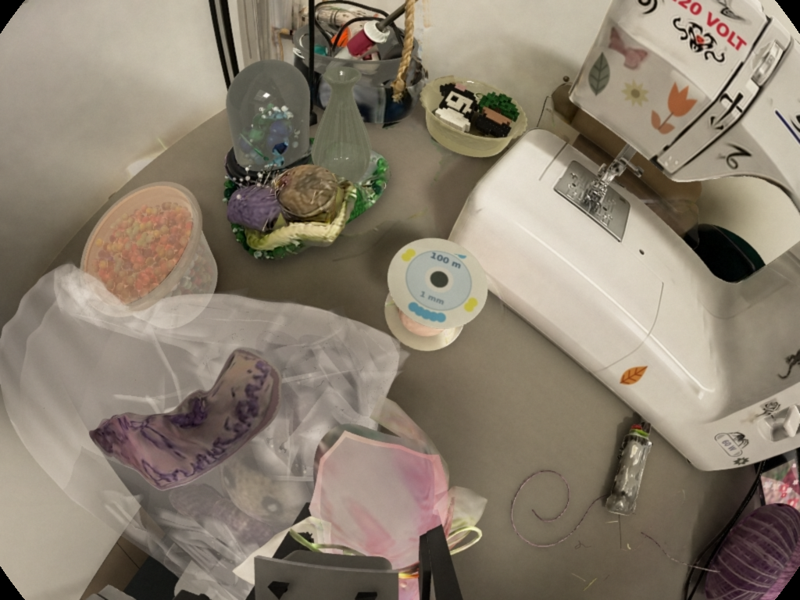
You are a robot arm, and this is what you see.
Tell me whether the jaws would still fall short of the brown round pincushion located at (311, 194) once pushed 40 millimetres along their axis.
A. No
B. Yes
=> B. Yes
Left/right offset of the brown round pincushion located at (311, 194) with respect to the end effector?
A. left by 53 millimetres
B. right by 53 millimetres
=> A. left by 53 millimetres
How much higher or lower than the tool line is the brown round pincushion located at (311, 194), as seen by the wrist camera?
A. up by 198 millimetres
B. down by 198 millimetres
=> A. up by 198 millimetres
